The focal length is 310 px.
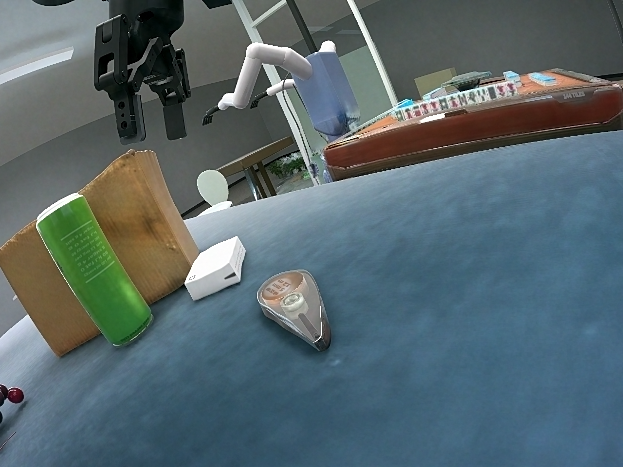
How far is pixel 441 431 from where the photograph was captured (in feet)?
0.281

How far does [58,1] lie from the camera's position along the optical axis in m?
0.196

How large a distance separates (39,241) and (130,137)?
184 mm

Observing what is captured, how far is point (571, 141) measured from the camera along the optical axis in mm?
247

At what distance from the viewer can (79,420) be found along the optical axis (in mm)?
154

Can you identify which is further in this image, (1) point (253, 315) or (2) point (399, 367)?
(1) point (253, 315)

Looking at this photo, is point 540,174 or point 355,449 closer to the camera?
point 355,449

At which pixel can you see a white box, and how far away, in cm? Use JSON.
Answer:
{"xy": [202, 280], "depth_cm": 26.9}

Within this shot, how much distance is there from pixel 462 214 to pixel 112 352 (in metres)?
0.336

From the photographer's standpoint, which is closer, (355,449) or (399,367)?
(355,449)

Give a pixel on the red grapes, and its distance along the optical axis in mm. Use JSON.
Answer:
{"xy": [14, 391], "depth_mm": 186}

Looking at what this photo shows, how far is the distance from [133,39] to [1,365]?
2.119ft

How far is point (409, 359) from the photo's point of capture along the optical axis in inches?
4.86

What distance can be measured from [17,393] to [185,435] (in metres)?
0.266

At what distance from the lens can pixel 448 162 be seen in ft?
1.137

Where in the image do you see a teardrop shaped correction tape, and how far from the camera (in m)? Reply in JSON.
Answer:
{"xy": [277, 296], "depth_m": 0.197}

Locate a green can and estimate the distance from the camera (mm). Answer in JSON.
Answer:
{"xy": [60, 228], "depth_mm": 200}

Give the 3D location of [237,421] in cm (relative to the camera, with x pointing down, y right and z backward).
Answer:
(9.0, -3.5, -12.5)

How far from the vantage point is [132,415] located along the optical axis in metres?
0.148

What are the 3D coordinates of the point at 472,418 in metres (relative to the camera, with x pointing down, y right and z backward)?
(0.065, 0.057, -0.084)

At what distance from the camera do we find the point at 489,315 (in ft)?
0.404
